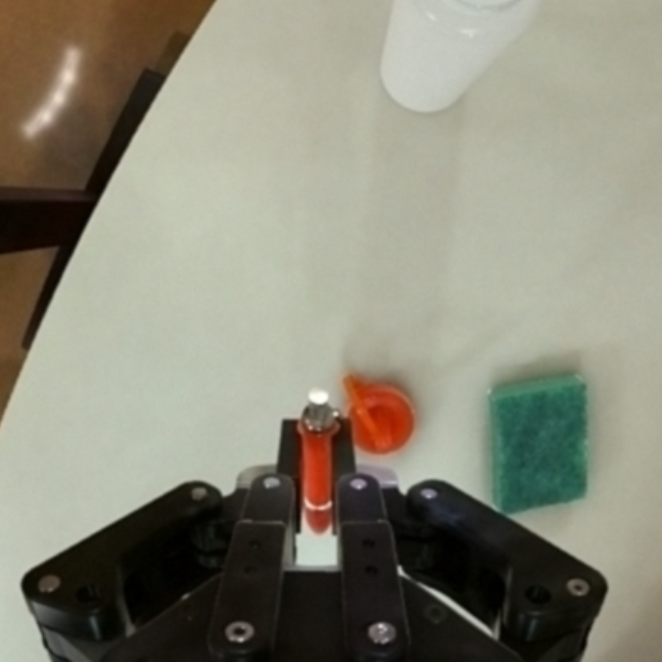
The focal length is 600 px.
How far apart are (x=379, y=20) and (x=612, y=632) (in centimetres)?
47.7

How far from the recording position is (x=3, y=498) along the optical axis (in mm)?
395

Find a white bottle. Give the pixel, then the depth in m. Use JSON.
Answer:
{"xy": [441, 11], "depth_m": 0.181}

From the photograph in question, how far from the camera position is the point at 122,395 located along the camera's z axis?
1.230 ft

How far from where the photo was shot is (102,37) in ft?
3.421

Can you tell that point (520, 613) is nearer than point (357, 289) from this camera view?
Yes

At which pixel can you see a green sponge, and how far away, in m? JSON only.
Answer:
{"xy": [552, 432], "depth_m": 0.350}

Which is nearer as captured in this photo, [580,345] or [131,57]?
[580,345]

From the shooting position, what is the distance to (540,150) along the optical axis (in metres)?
0.337

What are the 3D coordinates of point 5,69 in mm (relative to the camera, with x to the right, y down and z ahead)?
(-690, -546, 1056)

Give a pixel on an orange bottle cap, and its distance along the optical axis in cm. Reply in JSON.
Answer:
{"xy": [394, 420], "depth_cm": 35.7}

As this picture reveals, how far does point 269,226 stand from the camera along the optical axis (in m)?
0.351

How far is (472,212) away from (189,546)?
0.259 meters

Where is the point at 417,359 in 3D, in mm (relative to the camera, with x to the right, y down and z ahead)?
(53, 17, 364)

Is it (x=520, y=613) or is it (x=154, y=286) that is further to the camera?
(x=154, y=286)

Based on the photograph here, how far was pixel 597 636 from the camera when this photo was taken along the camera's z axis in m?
0.405

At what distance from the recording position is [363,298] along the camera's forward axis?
0.358 meters

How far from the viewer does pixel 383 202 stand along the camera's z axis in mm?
347

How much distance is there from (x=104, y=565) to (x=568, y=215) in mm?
321

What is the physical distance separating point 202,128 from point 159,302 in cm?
11.0
